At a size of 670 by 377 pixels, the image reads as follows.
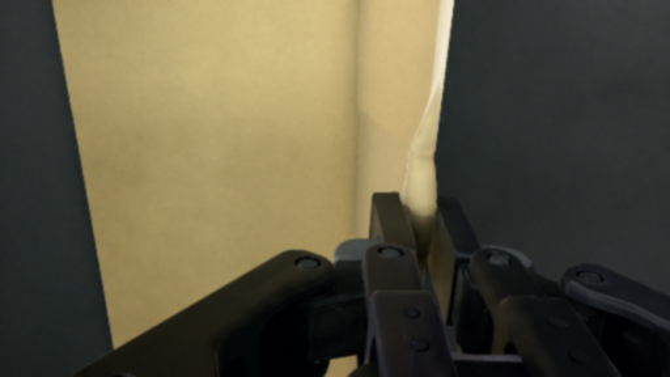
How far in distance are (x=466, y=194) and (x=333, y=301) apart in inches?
8.85

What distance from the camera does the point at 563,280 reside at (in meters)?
0.123

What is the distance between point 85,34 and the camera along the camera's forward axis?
285mm

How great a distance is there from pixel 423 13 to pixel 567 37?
0.348 ft

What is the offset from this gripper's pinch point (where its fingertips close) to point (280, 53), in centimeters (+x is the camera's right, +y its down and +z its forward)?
(-5.0, -7.9, 12.1)

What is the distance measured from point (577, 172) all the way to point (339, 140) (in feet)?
0.445

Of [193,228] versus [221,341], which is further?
[193,228]

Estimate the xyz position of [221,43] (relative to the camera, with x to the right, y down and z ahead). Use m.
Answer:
(-0.057, -0.072, 0.290)

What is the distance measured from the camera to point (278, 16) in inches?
11.28

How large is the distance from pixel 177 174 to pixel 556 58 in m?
0.211

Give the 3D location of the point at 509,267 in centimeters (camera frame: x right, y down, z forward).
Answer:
(3.7, 1.7, 12.4)

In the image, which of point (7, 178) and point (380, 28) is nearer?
point (380, 28)

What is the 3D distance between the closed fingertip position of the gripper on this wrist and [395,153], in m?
0.097

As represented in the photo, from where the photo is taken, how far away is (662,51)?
30.0cm

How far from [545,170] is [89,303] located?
0.920ft

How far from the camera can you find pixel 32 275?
34.4 centimetres

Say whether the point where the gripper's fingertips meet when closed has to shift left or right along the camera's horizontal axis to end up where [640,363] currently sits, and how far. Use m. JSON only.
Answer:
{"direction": "right", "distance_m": 0.041}

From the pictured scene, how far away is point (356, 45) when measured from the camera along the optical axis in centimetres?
29.3

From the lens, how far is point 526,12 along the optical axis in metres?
0.290

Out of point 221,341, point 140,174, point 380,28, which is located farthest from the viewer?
point 140,174

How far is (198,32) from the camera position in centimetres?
28.7

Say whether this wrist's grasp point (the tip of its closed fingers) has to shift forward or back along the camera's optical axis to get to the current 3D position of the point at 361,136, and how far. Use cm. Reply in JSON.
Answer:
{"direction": "forward", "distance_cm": 13.7}

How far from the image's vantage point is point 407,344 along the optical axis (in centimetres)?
8.8

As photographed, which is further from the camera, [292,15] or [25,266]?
[25,266]

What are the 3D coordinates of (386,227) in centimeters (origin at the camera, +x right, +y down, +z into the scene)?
(1.3, 1.0, 14.4)

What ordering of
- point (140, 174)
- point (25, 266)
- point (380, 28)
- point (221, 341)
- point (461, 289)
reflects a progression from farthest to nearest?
point (25, 266) → point (140, 174) → point (380, 28) → point (461, 289) → point (221, 341)
